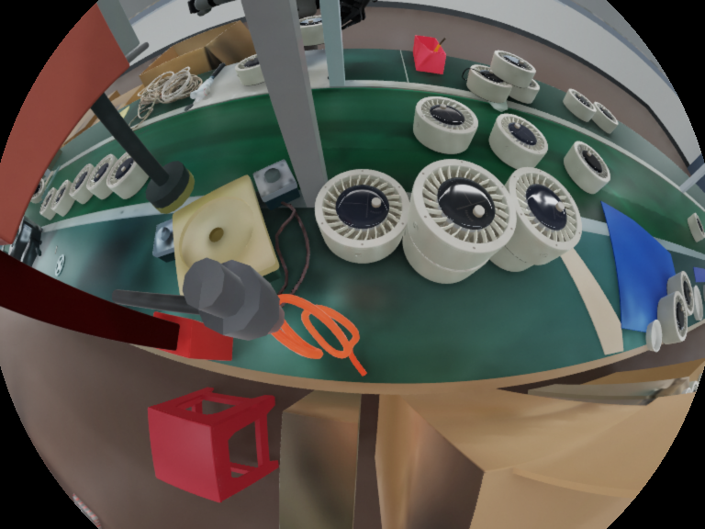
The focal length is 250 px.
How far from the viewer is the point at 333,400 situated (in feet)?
1.350

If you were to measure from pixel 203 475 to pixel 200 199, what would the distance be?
0.778 meters

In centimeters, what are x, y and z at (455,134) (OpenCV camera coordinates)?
(20.7, -26.0, 43.1)

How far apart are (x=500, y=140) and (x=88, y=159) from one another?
5.352 feet

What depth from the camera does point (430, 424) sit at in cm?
25.6

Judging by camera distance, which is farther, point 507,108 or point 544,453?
point 507,108

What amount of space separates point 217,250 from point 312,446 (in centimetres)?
32.3

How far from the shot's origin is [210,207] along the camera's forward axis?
0.397 metres

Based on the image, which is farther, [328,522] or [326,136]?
[326,136]

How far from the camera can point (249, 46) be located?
2.953 feet

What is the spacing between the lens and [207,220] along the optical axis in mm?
387

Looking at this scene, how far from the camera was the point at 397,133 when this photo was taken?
0.518m

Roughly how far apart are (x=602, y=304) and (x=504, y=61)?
2.258ft

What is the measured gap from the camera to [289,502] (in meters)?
0.234

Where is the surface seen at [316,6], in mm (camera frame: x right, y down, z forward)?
(-154, -1096, 667)

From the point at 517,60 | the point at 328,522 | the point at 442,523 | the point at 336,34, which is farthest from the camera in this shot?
the point at 517,60

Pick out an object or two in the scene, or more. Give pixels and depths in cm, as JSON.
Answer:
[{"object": "red stool", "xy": [176, 438], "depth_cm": 51.8}, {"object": "blue sheet", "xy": [636, 254], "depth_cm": 37.5}]

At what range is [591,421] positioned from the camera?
0.147 metres
